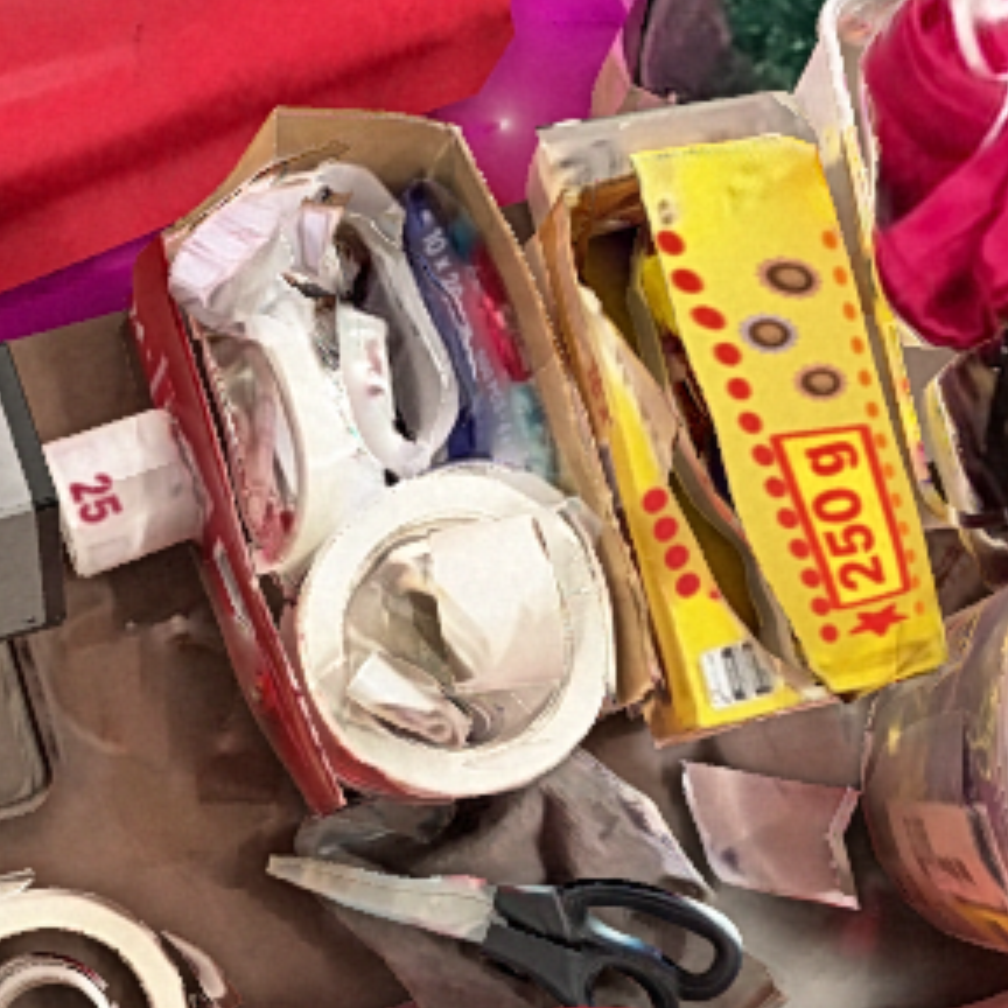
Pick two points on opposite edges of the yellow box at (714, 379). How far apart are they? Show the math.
Physical span ≈ 19.0 cm
Edges: (657, 151), (797, 710)
Span in pixels = √((797 − 657)² + (710 − 151)²) = 576 px
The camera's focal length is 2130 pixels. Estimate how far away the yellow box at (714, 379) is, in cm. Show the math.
Distance = focal length × physical span ÷ span in pixels = 2130 × 19.0 ÷ 576 = 70.3 cm
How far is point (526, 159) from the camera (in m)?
1.037
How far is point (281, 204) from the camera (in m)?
0.711
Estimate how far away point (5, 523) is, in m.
0.491
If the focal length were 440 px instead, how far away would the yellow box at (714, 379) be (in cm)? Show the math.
Distance = focal length × physical span ÷ span in pixels = 440 × 19.0 ÷ 576 = 14.5 cm
